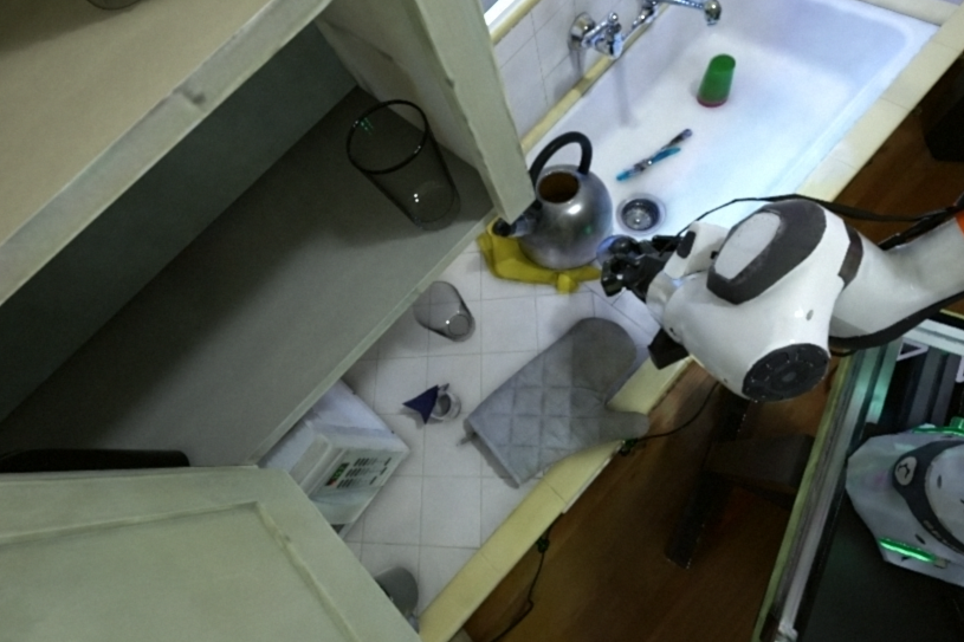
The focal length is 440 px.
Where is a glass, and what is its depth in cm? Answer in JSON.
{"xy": [387, 144], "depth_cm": 46.1}
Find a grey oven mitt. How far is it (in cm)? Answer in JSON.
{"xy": [560, 413], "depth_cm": 71.9}
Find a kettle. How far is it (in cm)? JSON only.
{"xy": [580, 213], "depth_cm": 74.0}
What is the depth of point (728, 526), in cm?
139.1
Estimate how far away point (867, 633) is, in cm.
53.3
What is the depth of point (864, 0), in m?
0.910
